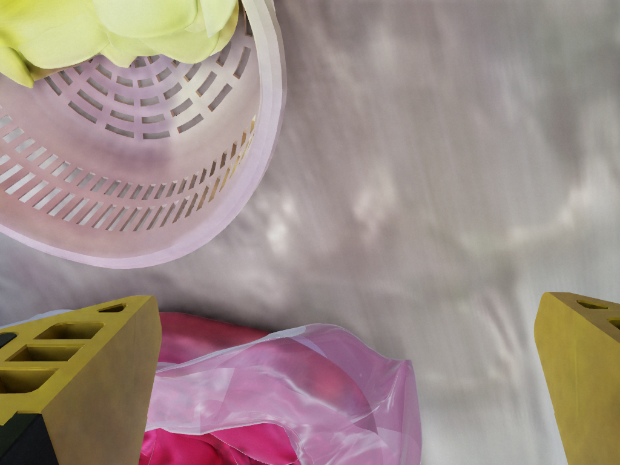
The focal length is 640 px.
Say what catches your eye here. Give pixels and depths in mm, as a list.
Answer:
- pink plastic basket (191, 149): 337 mm

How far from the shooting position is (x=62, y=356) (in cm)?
12.3

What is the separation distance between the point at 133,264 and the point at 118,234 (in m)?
0.025

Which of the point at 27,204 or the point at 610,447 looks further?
the point at 27,204

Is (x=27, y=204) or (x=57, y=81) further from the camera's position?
(x=57, y=81)

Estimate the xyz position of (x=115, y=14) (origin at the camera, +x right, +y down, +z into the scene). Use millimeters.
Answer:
(-83, -93, 270)

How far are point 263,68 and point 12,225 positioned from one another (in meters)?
0.167

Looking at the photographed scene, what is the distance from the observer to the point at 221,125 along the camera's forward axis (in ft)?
1.064

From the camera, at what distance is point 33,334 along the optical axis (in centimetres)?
12.7

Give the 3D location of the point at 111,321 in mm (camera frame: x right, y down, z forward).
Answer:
(-42, 19, 134)

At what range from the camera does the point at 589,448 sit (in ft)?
0.437

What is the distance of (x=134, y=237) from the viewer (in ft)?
0.999

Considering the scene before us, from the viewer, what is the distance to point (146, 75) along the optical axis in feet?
1.074

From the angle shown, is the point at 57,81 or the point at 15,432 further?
the point at 57,81

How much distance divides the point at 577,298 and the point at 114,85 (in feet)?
0.879

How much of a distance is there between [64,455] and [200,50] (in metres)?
0.210

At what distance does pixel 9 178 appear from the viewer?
1.088 feet

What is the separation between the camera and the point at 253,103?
0.991 feet
